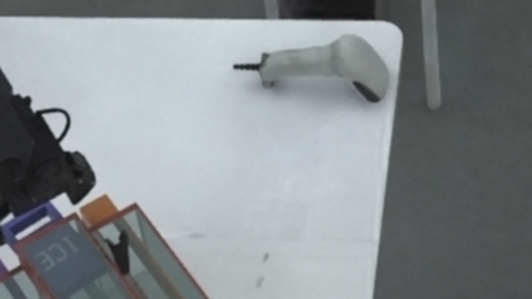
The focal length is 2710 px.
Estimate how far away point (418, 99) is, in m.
4.503
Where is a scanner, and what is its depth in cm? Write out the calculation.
Position in the image: (330, 62)
Edge pixels: (261, 54), (389, 71)
Apparent span = sqrt((389 - 261)**2 + (71 - 54)**2) = 129 px
Real span ~ 16.9 cm
Distance = focal length * real span / apparent span = 2710 * 16.9 / 129 = 355.0 cm
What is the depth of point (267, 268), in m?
3.373
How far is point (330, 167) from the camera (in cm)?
347.0
